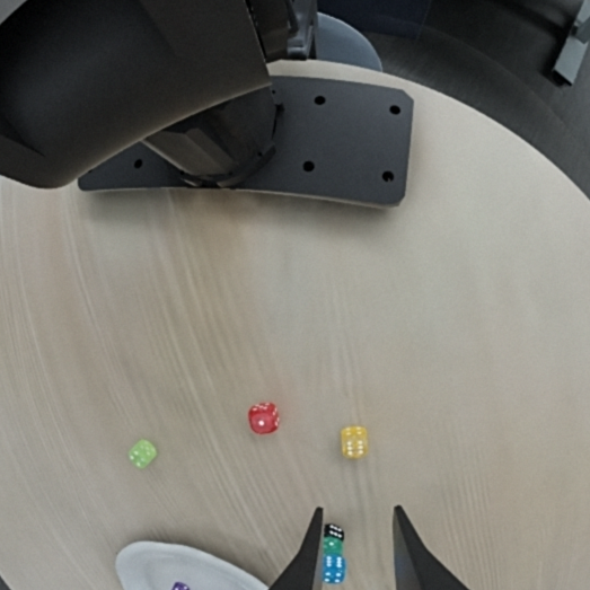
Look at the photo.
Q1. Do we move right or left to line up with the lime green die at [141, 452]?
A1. left

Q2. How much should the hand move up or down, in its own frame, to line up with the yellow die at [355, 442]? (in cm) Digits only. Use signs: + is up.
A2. 1

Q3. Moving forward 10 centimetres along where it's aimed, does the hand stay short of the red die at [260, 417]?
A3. No.

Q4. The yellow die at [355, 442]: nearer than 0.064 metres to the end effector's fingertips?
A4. Yes.

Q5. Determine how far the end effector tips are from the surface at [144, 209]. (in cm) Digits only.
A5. 20

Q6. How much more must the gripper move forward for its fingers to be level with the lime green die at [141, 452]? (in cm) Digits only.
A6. 5

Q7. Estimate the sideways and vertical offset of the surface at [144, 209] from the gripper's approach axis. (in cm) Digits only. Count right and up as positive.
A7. (-13, 14)

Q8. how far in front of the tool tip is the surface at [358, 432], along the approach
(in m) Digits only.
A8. 0.05

